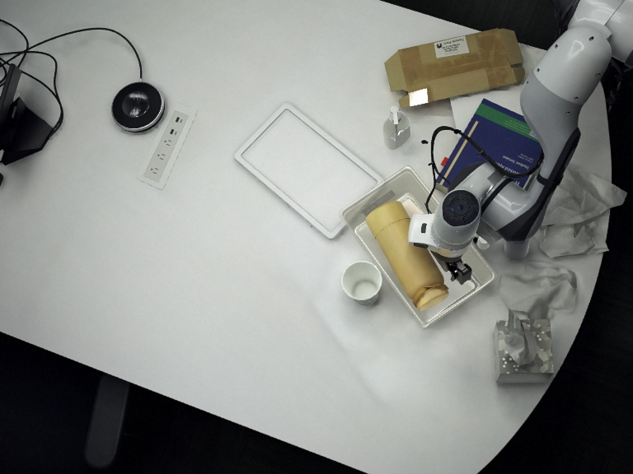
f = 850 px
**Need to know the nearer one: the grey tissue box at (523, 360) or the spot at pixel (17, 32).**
grey tissue box at (523, 360)

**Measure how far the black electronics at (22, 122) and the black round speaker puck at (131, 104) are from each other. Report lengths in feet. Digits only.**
0.9

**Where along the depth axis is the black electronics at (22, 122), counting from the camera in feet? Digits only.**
7.0

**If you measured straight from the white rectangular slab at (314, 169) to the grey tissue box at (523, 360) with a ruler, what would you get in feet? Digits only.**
2.2

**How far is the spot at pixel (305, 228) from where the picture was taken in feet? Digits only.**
6.5

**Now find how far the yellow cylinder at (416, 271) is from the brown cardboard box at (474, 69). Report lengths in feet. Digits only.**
1.7

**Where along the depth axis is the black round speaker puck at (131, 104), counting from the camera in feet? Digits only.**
7.0

